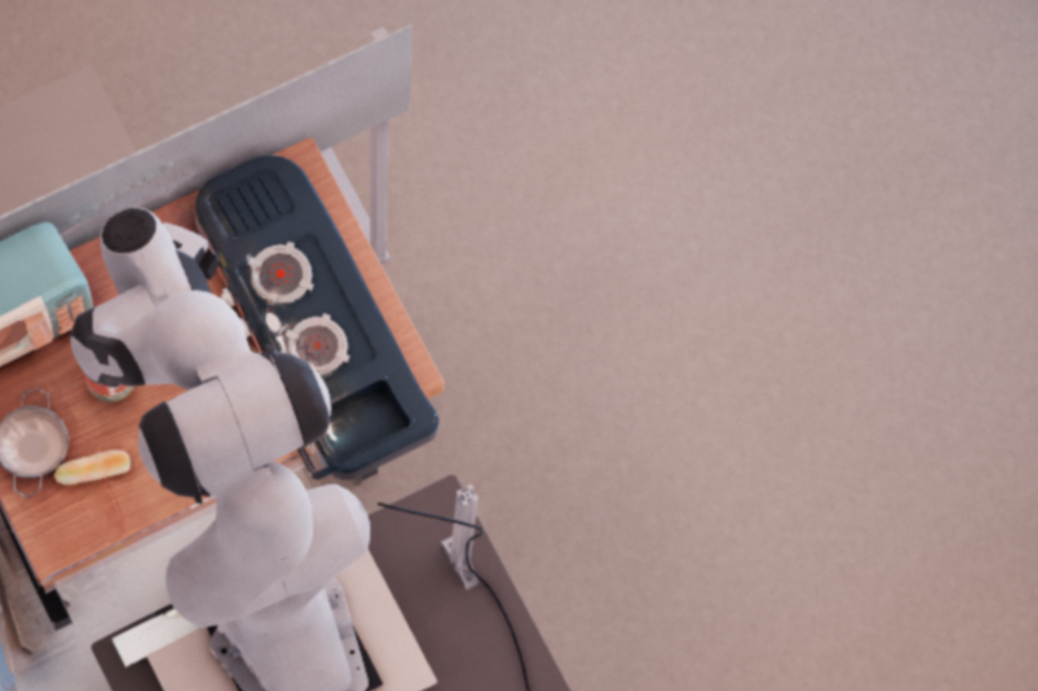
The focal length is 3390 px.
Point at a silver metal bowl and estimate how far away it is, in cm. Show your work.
Position in the image: (20, 444)
Opposite edges: (1, 420), (59, 463)
Span in the image = sqrt((59 - 1)^2 + (463 - 420)^2) = 72 px
Actual span ≈ 9.6 cm
Distance = focal length * actual span / span in the image = 3390 * 9.6 / 72 = 452.0 cm
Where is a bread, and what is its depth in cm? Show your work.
Position in the image: (96, 466)
Opposite edges: (54, 477), (129, 458)
Span in the image = sqrt((129 - 54)^2 + (477 - 458)^2) = 77 px
Actual span ≈ 10.1 cm
Distance = focal length * actual span / span in the image = 3390 * 10.1 / 77 = 444.7 cm
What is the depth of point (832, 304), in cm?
531.5
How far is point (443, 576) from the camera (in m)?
4.44
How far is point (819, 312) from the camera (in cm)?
531.1
